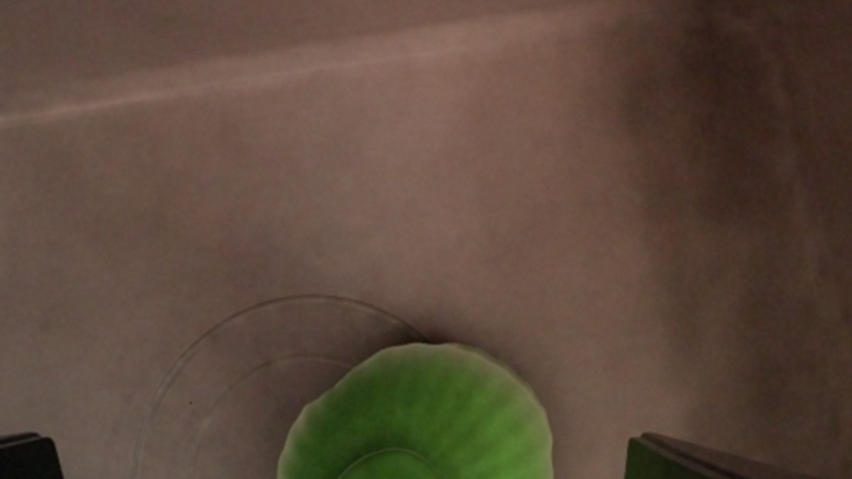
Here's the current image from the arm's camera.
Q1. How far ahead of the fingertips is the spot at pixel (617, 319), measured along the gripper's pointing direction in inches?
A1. Close to 2.3 inches.

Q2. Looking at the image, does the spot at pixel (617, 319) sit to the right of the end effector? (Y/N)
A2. Y

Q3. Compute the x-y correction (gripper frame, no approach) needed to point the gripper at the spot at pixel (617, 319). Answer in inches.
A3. It's 1.5 inches right and 1.2 inches down in the gripper's frame.

